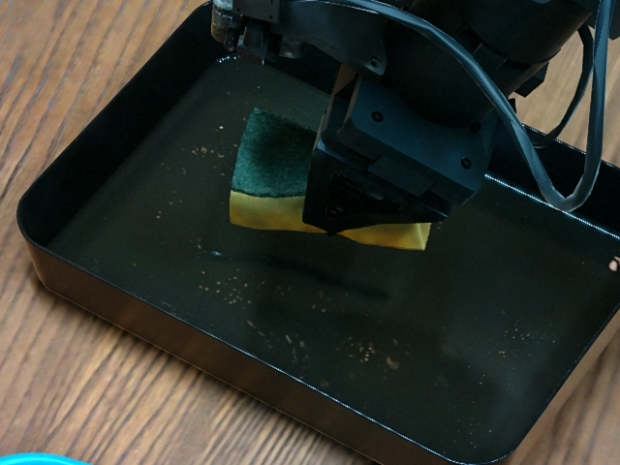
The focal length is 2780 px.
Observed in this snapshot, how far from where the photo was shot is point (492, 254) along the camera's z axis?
4.316 feet

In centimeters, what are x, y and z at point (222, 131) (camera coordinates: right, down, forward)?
(-4.3, -5.0, 136.7)

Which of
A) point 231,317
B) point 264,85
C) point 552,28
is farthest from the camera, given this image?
point 264,85

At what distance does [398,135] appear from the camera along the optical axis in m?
1.156

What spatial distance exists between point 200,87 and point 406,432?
23.2 centimetres

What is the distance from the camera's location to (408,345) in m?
1.282

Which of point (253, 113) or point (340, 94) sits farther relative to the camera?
point (253, 113)

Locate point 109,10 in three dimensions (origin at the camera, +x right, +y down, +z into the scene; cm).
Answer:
(-10.3, -11.5, 143.3)

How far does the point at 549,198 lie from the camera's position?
3.473 ft

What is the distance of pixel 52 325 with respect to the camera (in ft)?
4.274

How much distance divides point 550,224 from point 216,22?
0.758 ft

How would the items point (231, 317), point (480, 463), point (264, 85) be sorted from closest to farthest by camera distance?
point (480, 463) < point (231, 317) < point (264, 85)

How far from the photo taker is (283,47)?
1.178m

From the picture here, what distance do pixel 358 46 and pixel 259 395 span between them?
0.189 metres

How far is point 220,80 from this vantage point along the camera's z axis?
54.64 inches

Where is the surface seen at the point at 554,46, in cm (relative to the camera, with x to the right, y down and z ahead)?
(9.9, -7.6, 112.5)

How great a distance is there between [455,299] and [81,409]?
181mm

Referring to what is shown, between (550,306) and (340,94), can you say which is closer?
(340,94)

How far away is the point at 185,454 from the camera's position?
125.5 cm

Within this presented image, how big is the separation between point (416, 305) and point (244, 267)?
8.4 centimetres

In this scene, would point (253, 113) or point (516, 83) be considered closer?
point (516, 83)

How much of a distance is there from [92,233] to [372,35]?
0.223 meters

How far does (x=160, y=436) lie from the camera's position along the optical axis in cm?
126.2
